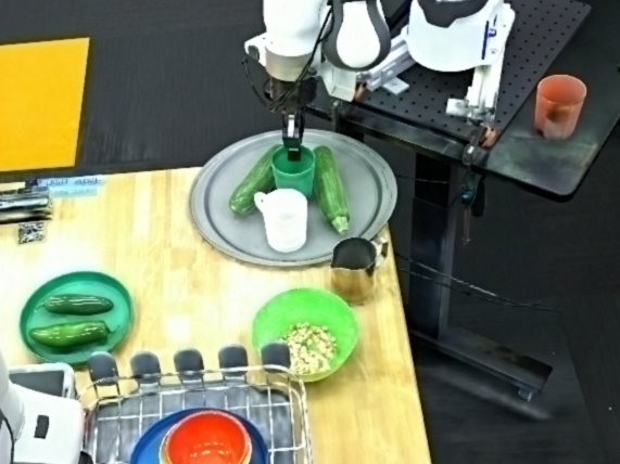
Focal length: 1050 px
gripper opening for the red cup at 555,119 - 7 centimetres.
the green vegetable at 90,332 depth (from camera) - 164 centimetres.
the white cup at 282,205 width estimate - 7 centimetres.
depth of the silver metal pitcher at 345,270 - 161 centimetres.
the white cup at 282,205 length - 11 centimetres.
